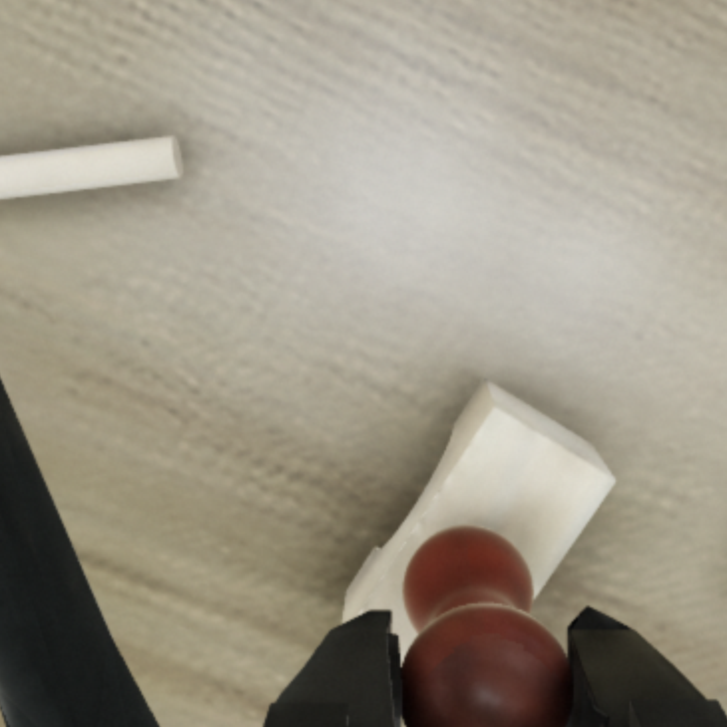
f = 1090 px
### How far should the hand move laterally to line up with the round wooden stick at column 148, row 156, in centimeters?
left: 6.6

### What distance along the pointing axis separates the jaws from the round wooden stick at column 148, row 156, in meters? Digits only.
0.062

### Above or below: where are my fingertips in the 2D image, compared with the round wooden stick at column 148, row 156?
below

